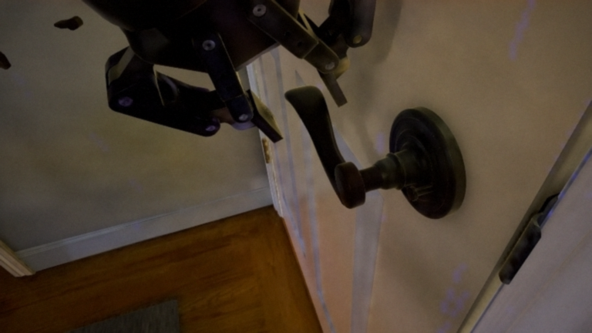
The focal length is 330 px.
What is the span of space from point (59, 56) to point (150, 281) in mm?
768

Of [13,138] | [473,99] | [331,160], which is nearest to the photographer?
[473,99]

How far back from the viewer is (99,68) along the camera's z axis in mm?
878

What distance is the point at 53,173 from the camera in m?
1.03

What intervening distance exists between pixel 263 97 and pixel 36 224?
2.951 feet

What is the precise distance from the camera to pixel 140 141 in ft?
3.43

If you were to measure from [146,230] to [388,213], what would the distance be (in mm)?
1224

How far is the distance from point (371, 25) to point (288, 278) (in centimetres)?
108.0

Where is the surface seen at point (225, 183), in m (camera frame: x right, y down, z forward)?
(-0.265, 0.062, 1.253)

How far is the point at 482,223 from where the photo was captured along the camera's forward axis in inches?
6.28

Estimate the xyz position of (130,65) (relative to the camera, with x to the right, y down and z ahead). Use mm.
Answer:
(-73, -45, 148)

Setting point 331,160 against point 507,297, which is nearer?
point 507,297

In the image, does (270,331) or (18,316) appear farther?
(18,316)

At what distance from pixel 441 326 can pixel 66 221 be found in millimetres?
1287

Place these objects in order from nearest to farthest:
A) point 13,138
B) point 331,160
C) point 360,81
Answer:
point 331,160 → point 360,81 → point 13,138

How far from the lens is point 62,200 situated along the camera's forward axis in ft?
3.59

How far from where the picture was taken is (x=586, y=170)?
0.324 feet

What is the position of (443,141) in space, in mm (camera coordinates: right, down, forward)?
(72, -12, 163)

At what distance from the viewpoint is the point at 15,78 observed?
83.5cm

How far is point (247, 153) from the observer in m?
1.19

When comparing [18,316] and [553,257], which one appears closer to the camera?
[553,257]

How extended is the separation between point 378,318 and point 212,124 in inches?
12.07

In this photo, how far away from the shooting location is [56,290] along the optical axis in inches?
46.63
